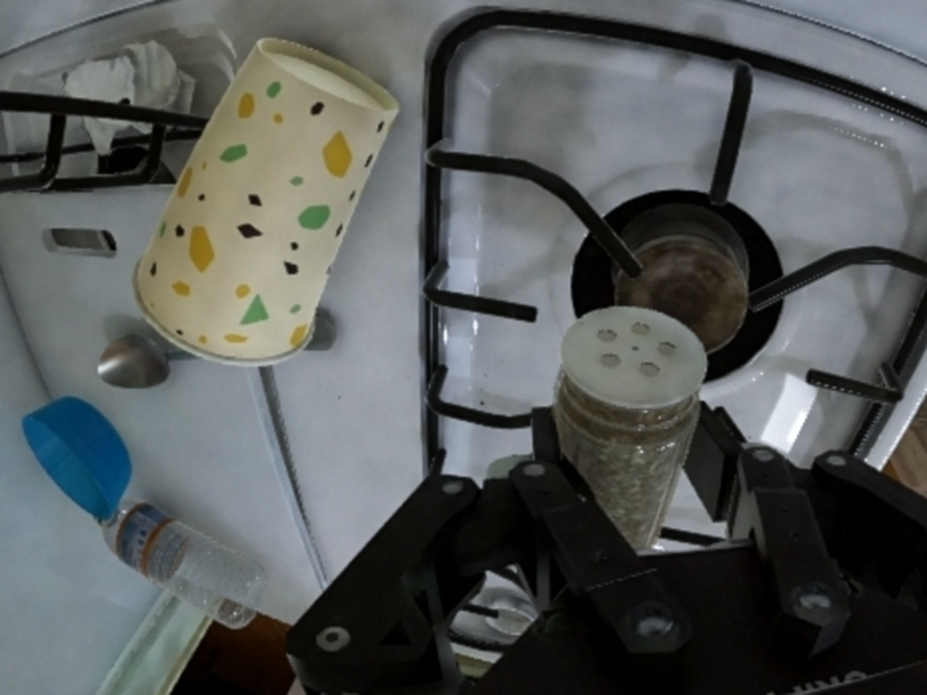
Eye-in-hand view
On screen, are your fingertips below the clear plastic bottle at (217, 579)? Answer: no
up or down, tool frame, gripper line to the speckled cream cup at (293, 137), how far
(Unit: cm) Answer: up: 9.4
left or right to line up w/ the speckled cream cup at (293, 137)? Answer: left
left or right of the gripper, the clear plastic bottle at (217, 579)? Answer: left
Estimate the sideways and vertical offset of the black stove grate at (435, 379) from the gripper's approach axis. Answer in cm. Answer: left: 7.1 / down: 1.8
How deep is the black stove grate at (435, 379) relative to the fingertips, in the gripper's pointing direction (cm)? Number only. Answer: 9.9
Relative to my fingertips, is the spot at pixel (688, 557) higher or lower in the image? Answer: lower
